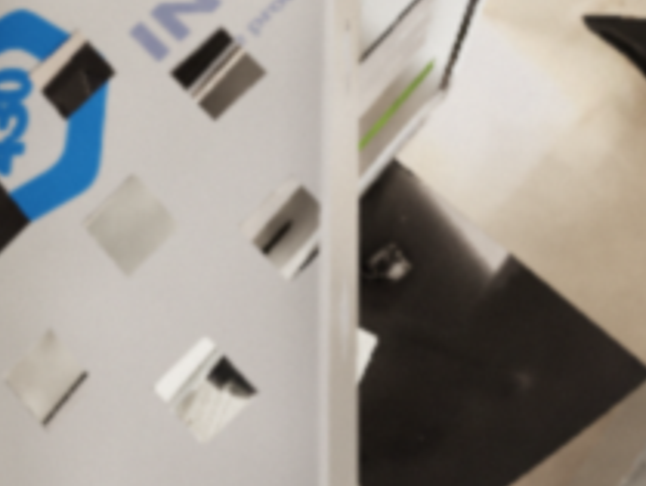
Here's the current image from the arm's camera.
1. What's the distance to the spot at [239, 450] from the camera position? Roughly is fine. Tell me briefly.
Roughly 5 inches from the viewpoint.
2. What's the straight distance from the spot at [69, 171] over to the spot at [44, 41]? Roughly is fine. Answer in a sentence.
It comes to 1 inch.
3. Has the spot at [44, 41] got more than 10 inches of space between it and the camera? (Y/N)
N
4. How much is the distance from the spot at [60, 444] to the spot at [146, 177]? Roughly is fine. Answer in a sentence.
My estimate is 2 inches.
